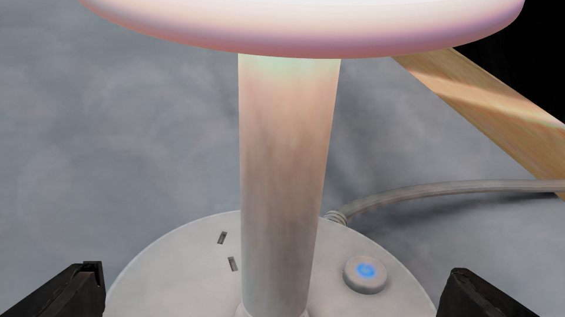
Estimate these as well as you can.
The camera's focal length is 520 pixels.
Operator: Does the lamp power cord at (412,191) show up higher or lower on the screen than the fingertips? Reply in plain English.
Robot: The lamp power cord at (412,191) is higher in the photo.
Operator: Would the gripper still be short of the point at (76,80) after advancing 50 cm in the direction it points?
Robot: Nope
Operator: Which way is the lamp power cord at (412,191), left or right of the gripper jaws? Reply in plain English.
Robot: It's right for the lamp power cord at (412,191).
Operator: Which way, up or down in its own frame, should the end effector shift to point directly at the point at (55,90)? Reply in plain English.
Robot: For pointing at the point at (55,90), the required vertical shift in the tool frame is down.
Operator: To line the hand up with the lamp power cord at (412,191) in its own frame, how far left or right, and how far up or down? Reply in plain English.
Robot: The gripper should go 6.9 cm right and 7.1 cm down.
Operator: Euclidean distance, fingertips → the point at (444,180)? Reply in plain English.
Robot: Something like 21.6 cm.
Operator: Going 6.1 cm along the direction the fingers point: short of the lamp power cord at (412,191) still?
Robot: Yep
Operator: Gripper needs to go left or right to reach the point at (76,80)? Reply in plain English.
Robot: For the point at (76,80), it's left.
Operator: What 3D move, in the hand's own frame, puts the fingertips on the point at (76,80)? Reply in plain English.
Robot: In the end effector's own frame, reaching the point at (76,80) takes a move of 13.3 cm left, 7.3 cm down and 26.6 cm forward.
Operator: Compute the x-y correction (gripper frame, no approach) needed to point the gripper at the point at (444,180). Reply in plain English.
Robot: Aligning the claw with the point at (444,180) in gripper coordinates takes 9.9 cm right and 9.1 cm down.
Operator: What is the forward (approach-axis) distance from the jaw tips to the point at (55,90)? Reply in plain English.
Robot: 25.0 cm from the fingertips.
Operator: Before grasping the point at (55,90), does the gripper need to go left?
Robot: Yep
